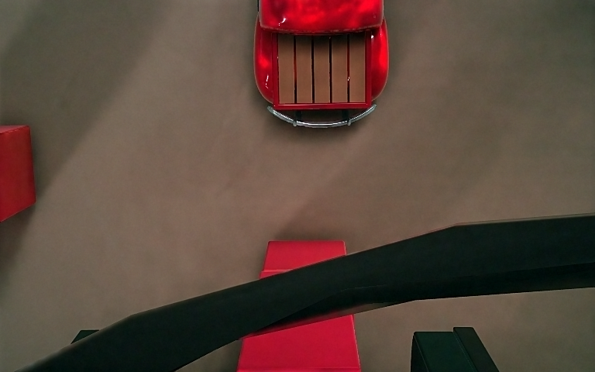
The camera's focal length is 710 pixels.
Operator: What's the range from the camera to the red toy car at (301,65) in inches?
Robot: I'd estimate 10 in.
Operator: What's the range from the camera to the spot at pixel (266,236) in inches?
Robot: I'd estimate 11 in.
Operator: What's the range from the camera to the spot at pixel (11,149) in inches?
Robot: I'd estimate 10 in.
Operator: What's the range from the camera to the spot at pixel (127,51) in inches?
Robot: I'd estimate 11 in.
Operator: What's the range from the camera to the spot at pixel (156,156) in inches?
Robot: I'd estimate 11 in.
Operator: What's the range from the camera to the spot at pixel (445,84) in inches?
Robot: I'd estimate 11 in.
